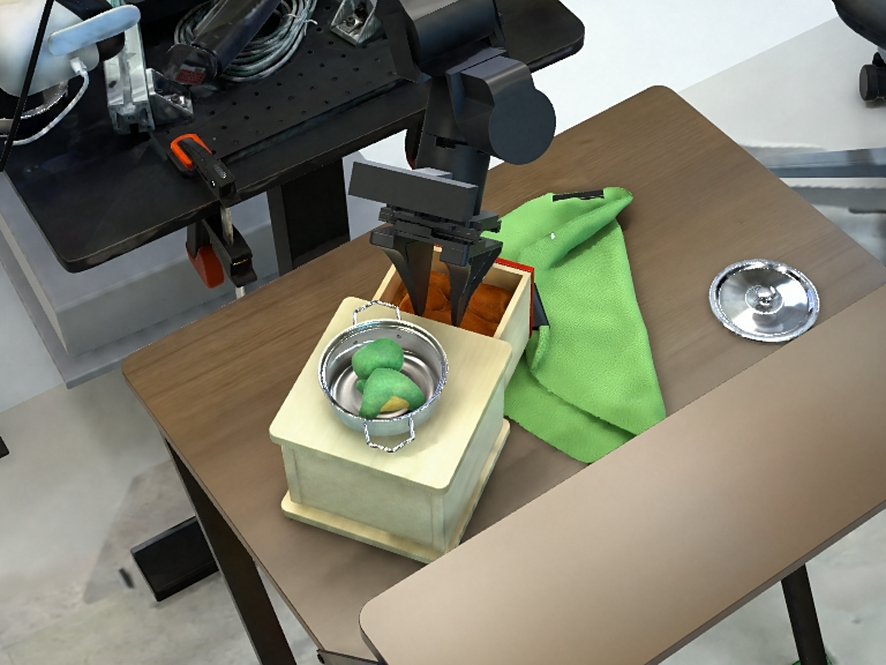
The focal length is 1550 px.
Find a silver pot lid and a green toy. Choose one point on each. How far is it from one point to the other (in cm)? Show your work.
Silver pot lid: at (791, 311), depth ≈ 139.1 cm
Green toy: at (383, 368), depth ≈ 117.9 cm
Difference across the image ≈ 36.1 cm
Depth difference = 139.1 - 117.9 = 21.2 cm
Straight-line distance = √(difference across the image² + depth difference²) = √(36.1² + 21.2²) = 41.9 cm
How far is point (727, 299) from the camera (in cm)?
140.2
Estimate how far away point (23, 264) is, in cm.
212.3
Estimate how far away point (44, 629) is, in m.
2.01
